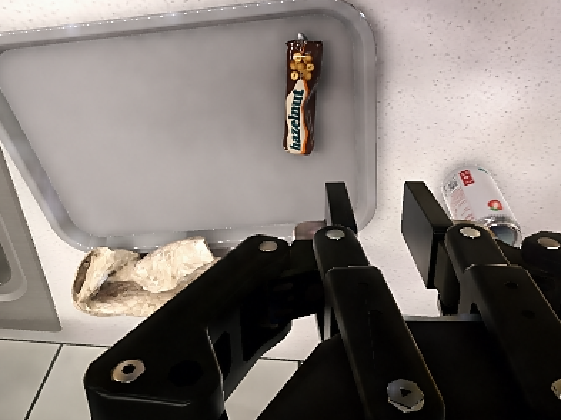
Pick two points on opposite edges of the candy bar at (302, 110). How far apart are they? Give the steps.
Physical span ~ 12.5 cm
Edges: (301, 154), (304, 34)
Span in the image = sqrt((304 - 301)**2 + (154 - 34)**2) = 120 px
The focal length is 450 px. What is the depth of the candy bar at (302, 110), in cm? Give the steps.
Depth = focal length * physical span / span in the image = 450 * 12.5 / 120 = 46.9 cm
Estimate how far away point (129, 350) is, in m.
0.082
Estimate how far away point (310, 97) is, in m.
0.462
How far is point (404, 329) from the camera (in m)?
0.081
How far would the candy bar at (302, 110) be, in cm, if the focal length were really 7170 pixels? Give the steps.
Depth = focal length * physical span / span in the image = 7170 * 12.5 / 120 = 746.9 cm
